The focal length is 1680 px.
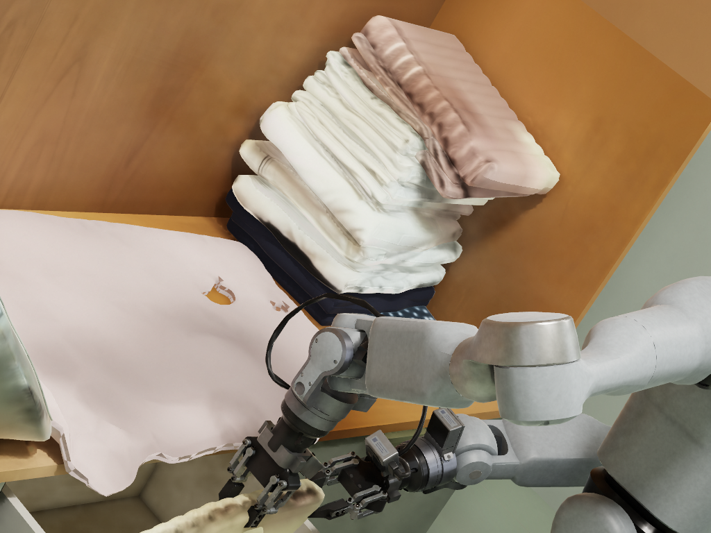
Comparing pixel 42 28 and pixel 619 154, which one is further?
pixel 619 154

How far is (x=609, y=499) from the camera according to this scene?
7.300 ft

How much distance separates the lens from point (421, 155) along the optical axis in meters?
2.66

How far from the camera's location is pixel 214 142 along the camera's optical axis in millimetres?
2741

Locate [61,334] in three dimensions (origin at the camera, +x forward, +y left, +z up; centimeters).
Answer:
(222.5, 39.0, -9.0)

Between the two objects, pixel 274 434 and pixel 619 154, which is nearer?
pixel 274 434

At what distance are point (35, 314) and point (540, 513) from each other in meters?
1.89

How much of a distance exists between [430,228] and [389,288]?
0.390 ft

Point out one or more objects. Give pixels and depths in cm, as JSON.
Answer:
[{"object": "folded white sheet", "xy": [389, 162], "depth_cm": 265.0}, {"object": "folded mauve ribbed towel", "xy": [464, 103], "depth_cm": 268.3}, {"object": "folded white cloth", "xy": [368, 96], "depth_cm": 270.7}]

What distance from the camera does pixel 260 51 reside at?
2669mm

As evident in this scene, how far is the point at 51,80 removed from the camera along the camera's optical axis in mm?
2386

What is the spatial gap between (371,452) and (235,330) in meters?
0.35

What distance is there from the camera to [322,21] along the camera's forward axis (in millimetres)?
2731

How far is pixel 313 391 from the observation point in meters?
2.03

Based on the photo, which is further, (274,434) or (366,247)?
(366,247)

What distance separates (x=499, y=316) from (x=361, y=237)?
0.88 metres

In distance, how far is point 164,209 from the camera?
276.4 centimetres

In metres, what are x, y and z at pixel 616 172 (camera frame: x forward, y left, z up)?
(2.735, -0.425, 0.154)
